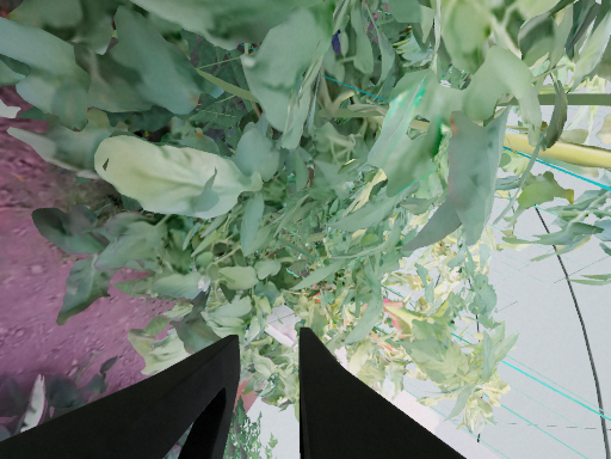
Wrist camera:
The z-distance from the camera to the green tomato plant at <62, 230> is 49 cm.
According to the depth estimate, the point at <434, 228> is 19 cm from the camera.
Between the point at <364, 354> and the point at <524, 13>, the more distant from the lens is the point at <364, 354>.
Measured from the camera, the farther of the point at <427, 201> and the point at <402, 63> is the point at <402, 63>.
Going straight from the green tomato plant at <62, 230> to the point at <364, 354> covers 63 cm.
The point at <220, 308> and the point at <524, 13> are 52 cm apart.
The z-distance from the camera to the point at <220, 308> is 48 cm.
